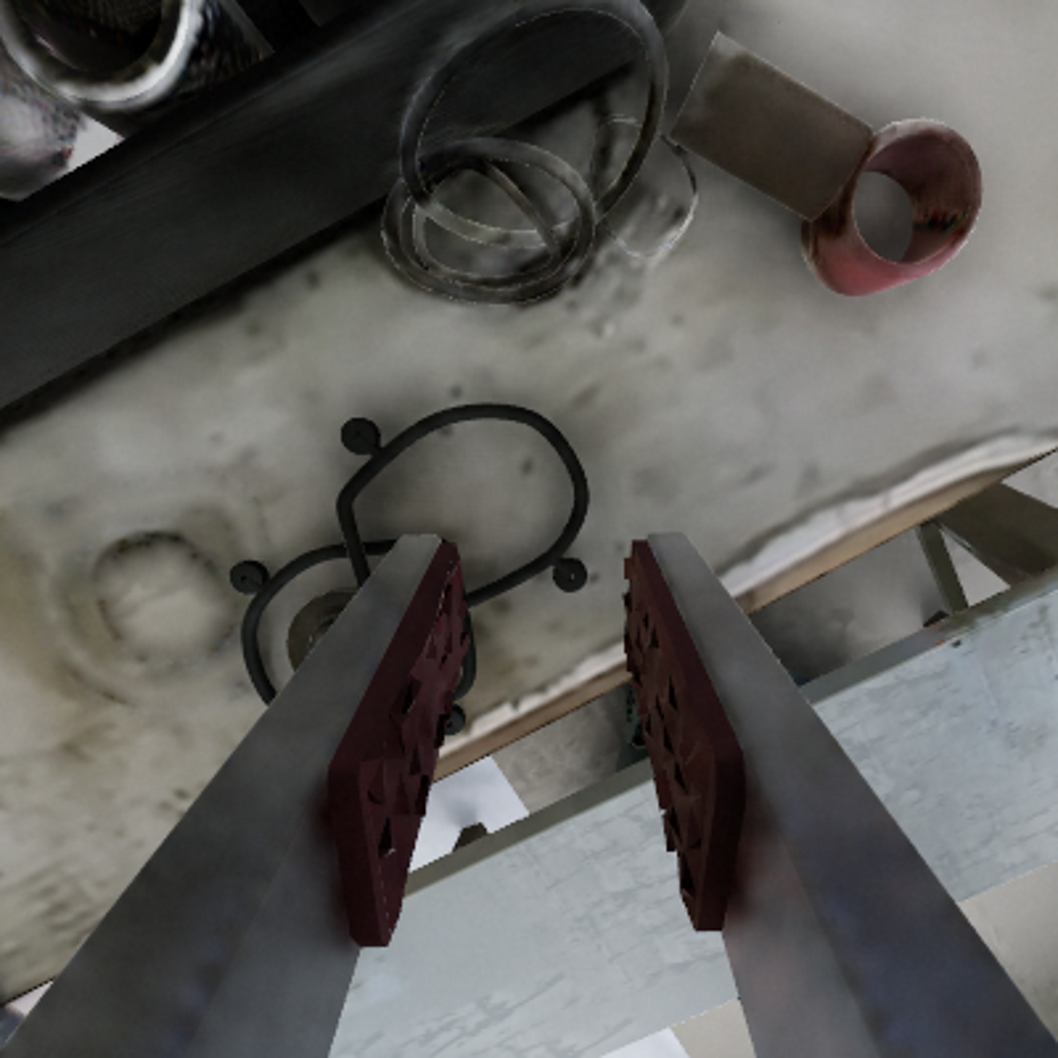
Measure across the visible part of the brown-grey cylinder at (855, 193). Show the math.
Real size ≈ 4.3 cm
Endpoints: (677, 121), (968, 239)
Size in the image = √((968 − 677)² + (239 − 121)²) = 314 px
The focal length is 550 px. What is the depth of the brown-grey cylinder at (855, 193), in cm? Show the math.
Depth = focal length × real size / size in the image = 550 × 4.3 / 314 = 7.5 cm
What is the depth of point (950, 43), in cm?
8.2
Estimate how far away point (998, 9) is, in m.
0.081
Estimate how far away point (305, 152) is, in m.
0.060
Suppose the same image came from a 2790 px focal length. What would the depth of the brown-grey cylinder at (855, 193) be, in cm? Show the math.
Depth = focal length × real size / size in the image = 2790 × 4.3 / 314 = 38.2 cm
